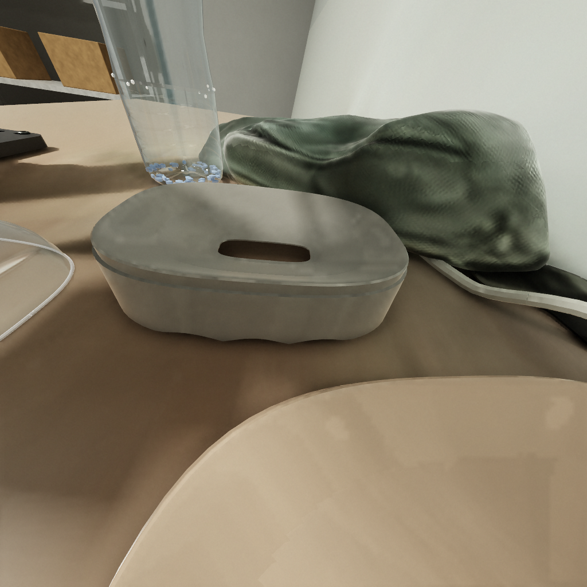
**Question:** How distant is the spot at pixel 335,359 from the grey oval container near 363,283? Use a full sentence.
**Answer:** The grey oval container near 363,283 and the spot at pixel 335,359 sit about 3.5 centimeters from each other.

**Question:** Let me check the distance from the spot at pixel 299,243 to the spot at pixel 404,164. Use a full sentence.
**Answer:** Going straight from the spot at pixel 299,243 to the spot at pixel 404,164 covers 6.9 centimeters.

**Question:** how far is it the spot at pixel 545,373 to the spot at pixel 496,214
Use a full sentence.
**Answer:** As the crow flies, the spot at pixel 545,373 to the spot at pixel 496,214 is 8.2 centimeters.

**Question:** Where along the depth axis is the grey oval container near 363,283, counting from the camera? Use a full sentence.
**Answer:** As far as I can tell, the grey oval container near 363,283 is 7.2 centimeters from the camera.

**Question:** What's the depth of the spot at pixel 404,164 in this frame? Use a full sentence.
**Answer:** The range from the camera to the spot at pixel 404,164 is 10.7 centimeters.

